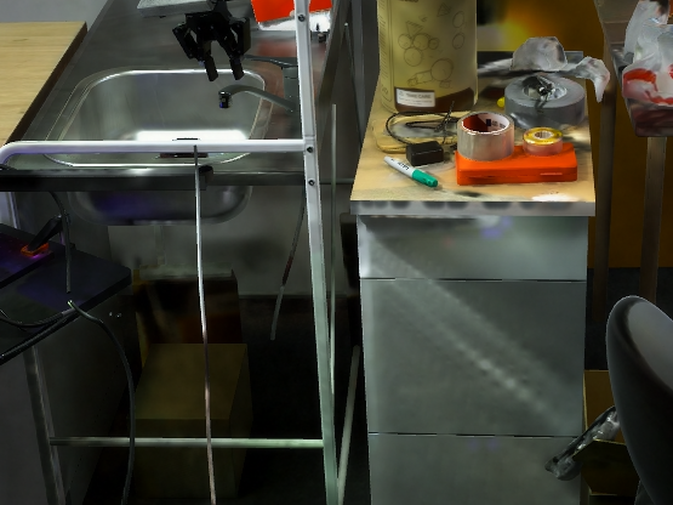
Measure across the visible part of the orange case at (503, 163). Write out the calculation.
Real span ≈ 20.0 cm
Endpoints: (455, 166), (577, 161)
Span in the image = √((577 - 455)² + (166 - 161)²) = 122 px
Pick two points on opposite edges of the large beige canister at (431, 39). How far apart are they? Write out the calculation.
Real span ≈ 17.6 cm
Endpoints: (378, 40), (476, 39)
Span in the image = √((476 - 378)² + (40 - 39)²) = 98 px
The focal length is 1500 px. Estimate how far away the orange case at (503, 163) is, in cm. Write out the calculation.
Distance from the camera = focal length × real span / span in the image = 1500 × 20.0 / 122 = 245.9 cm
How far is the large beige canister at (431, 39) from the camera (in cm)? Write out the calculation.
Distance from the camera = focal length × real span / span in the image = 1500 × 17.6 / 98 = 269.4 cm
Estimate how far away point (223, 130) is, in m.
3.011
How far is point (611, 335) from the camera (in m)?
2.014
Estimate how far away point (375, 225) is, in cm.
247.7
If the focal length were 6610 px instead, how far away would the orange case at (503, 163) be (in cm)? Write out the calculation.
Distance from the camera = focal length × real span / span in the image = 6610 × 20.0 / 122 = 1083.6 cm
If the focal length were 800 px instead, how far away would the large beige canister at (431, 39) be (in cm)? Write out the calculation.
Distance from the camera = focal length × real span / span in the image = 800 × 17.6 / 98 = 143.7 cm
